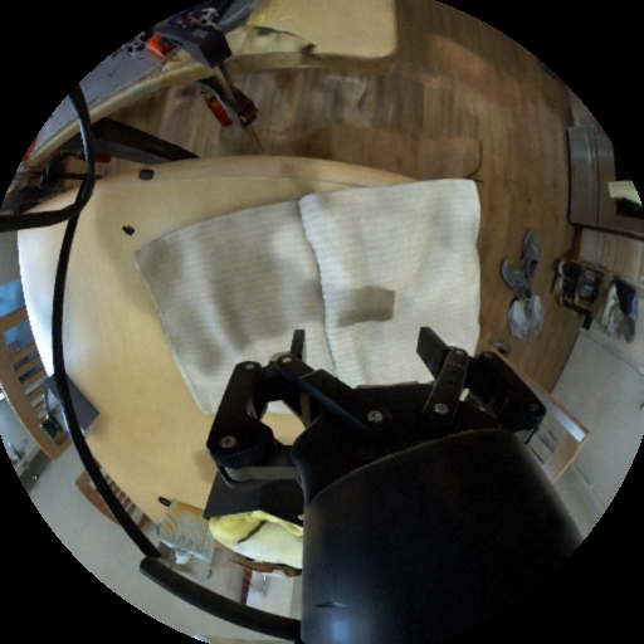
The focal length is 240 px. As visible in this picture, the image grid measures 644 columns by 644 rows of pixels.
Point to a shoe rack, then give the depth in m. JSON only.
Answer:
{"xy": [584, 294], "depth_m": 0.810}

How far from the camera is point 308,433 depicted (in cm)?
7.6

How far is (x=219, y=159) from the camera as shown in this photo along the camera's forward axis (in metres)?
0.162

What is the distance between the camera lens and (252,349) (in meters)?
0.222

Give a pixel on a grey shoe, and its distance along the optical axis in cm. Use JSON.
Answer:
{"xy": [516, 282], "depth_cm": 92.6}

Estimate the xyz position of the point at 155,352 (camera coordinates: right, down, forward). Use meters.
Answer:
(-0.200, 0.037, 0.232)

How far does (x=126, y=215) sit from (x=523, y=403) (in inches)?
13.66

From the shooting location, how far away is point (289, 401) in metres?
0.120

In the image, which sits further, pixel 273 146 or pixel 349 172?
pixel 273 146

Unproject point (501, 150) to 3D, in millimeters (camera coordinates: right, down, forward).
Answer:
(913, -875, 716)

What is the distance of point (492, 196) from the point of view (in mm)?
822

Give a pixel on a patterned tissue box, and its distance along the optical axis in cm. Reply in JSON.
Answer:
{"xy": [190, 530], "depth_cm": 34.4}

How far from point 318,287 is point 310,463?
0.512ft

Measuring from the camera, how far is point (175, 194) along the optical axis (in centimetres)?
16.9

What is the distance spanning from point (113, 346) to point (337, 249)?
12.25 inches

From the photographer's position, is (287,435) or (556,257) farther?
(556,257)

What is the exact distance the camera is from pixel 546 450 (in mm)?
348

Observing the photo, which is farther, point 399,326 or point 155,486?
point 155,486

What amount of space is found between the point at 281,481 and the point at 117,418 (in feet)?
1.061

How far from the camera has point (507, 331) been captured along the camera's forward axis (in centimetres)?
110.1
